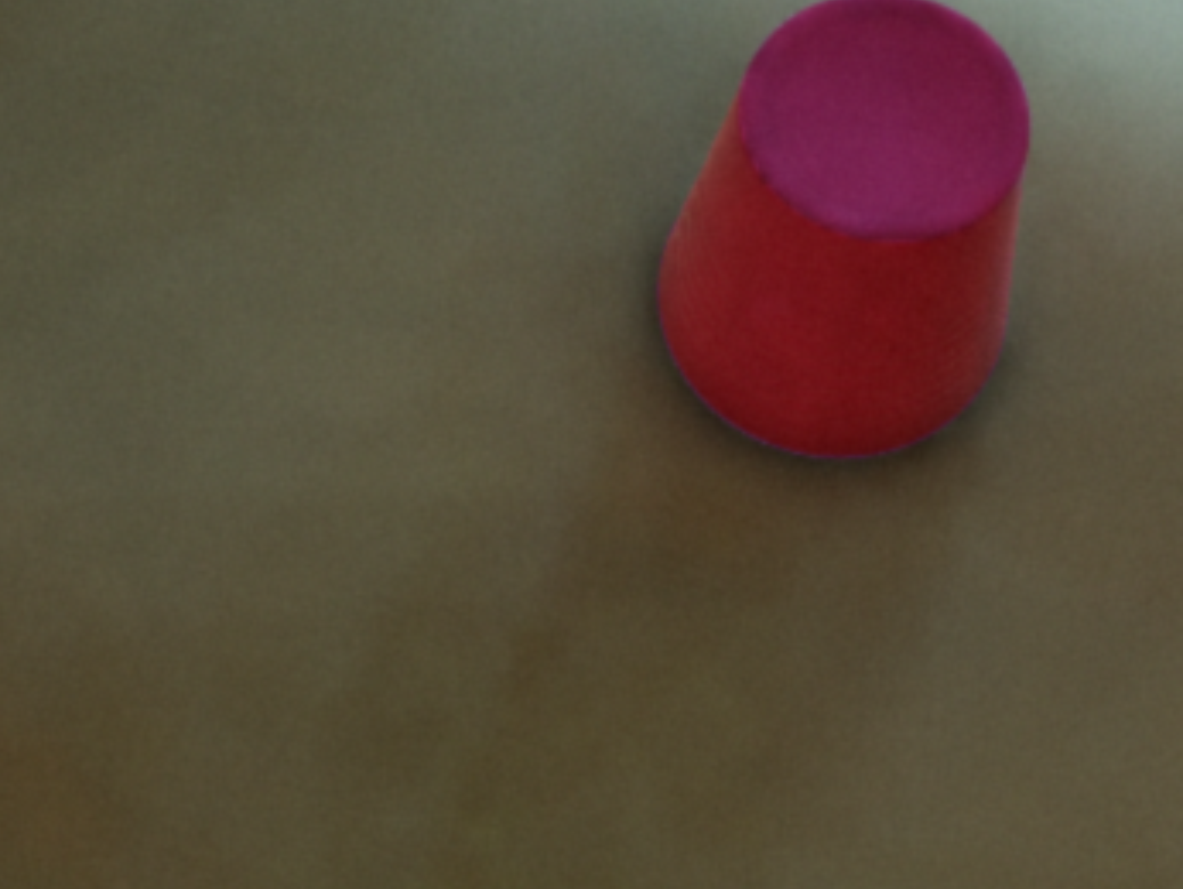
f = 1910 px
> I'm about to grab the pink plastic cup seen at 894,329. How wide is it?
6.7 centimetres.
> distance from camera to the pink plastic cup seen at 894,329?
35.9 centimetres.
